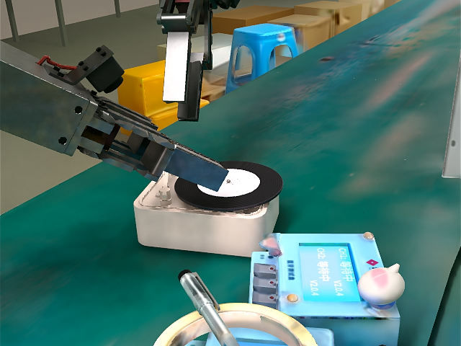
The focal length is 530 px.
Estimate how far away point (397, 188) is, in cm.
59.9
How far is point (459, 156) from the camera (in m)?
0.599
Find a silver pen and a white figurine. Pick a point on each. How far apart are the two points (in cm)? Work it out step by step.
Silver pen: at (191, 285), depth: about 33.7 cm
White figurine: at (383, 279), depth: about 33.1 cm
Gap in the image plane: about 11.9 cm
Depth gap = 33.7 - 33.1 = 0.6 cm
Straight-line distance = sqrt(gap in the image plane^2 + depth gap^2) = sqrt(11.9^2 + 0.6^2) = 11.9 cm
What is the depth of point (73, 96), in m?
0.342
